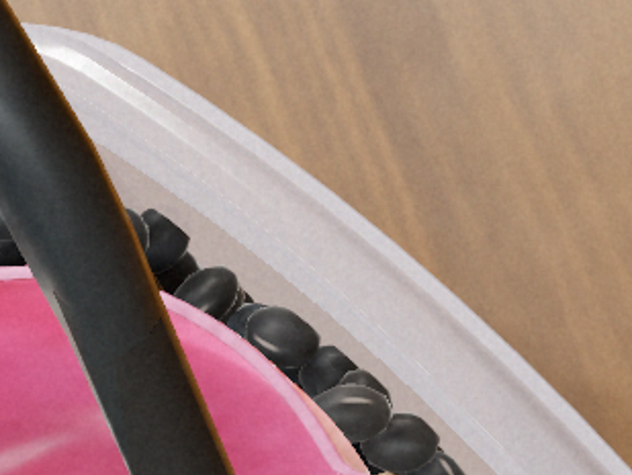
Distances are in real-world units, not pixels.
* **distance pixel <328, 52> to pixel <219, 308>:** 6 cm.
* **pixel <563, 256> camera depth:** 44 cm.
* **dist pixel <397, 52> to pixel <3, 242>:** 6 cm.
* **measured depth of pixel <328, 52>:** 45 cm.
* **pixel <3, 242> z distance from camera:** 43 cm.
